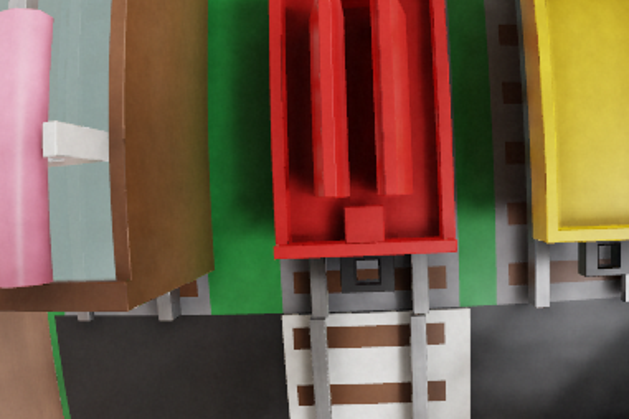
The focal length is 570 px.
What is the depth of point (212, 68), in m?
0.214
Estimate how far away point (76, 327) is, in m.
0.224
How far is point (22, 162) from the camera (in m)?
0.112
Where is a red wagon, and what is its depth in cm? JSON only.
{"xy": [367, 63], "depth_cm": 17.9}
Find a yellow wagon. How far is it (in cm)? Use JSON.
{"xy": [619, 91], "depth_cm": 17.9}
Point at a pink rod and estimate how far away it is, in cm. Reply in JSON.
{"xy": [15, 81], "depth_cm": 10.9}
